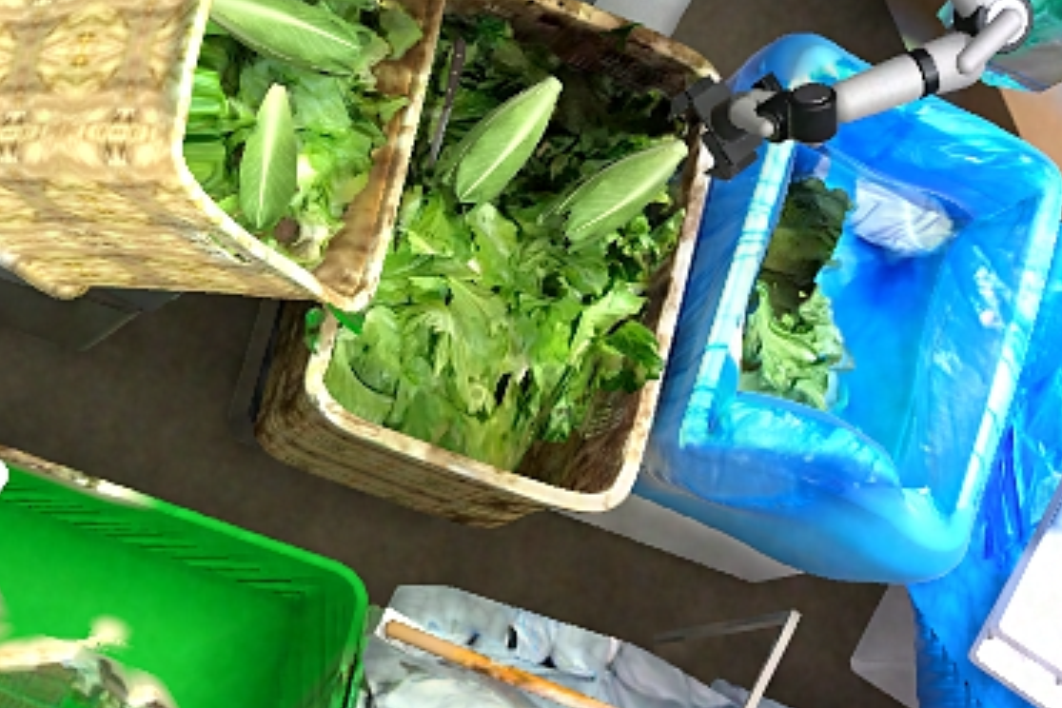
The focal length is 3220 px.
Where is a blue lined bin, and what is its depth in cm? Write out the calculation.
Pixel: (929, 421)
Edges: (685, 283), (1018, 374)
Size in pixels = √((1018 - 685)² + (374 - 283)²) = 345 px
Real size ≈ 49.5 cm
Depth = focal length × real size / size in pixels = 3220 × 49.5 / 345 = 462.0 cm
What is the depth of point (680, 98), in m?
4.276
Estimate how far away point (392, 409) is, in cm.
438.6
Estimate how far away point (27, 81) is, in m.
3.981
